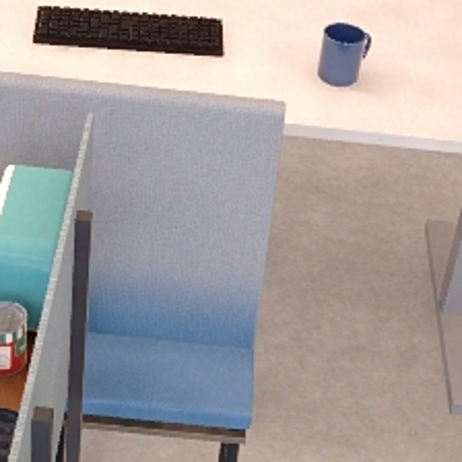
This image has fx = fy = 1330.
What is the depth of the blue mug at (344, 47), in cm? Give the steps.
True size ≈ 12.0 cm
Endpoints: (338, 86), (349, 24)
Size in the image = √((349 - 338)² + (86 - 24)²) = 63 px
Depth = focal length · true size / size in the image = 1330 · 12.0 / 63 = 253.3 cm
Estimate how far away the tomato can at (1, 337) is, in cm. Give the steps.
True size ≈ 10.2 cm
Endpoints: (1, 301), (1, 376)
Size in the image = 376 - 301 = 75 px
Depth = focal length · true size / size in the image = 1330 · 10.2 / 75 = 180.9 cm
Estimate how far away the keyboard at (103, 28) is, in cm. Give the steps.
True size ≈ 35.5 cm
Endpoints: (35, 24), (222, 37)
Size in the image = √((222 - 35)² + (37 - 24)²) = 187 px
Depth = focal length · true size / size in the image = 1330 · 35.5 / 187 = 252.5 cm
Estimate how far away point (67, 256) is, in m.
1.706
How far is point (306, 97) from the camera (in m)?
2.421
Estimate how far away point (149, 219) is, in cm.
211.3
